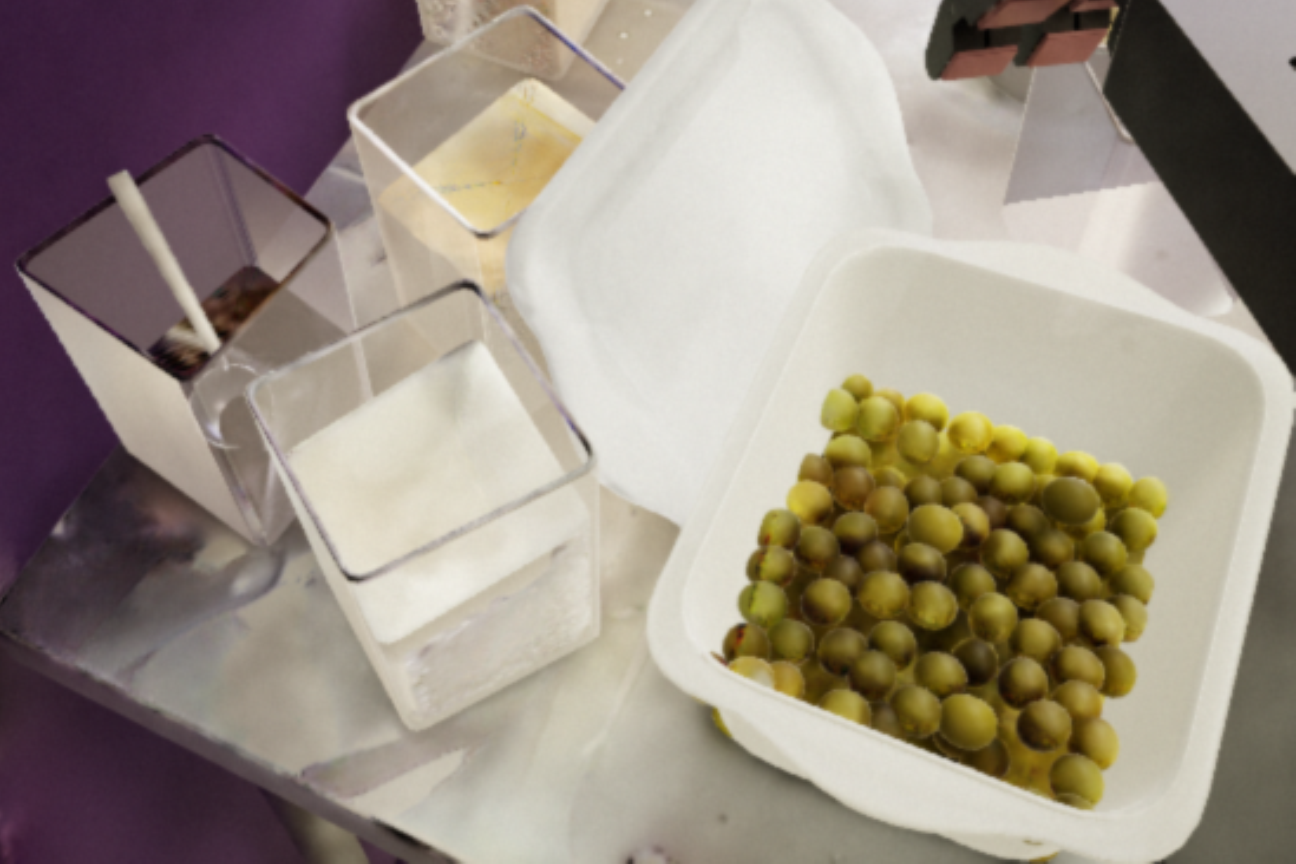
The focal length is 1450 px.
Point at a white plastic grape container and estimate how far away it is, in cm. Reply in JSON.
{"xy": [1176, 421], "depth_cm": 57.9}
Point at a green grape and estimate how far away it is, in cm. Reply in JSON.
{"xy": [1072, 664], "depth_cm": 53.4}
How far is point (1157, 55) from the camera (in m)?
0.373
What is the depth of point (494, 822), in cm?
55.9
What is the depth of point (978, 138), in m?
0.750
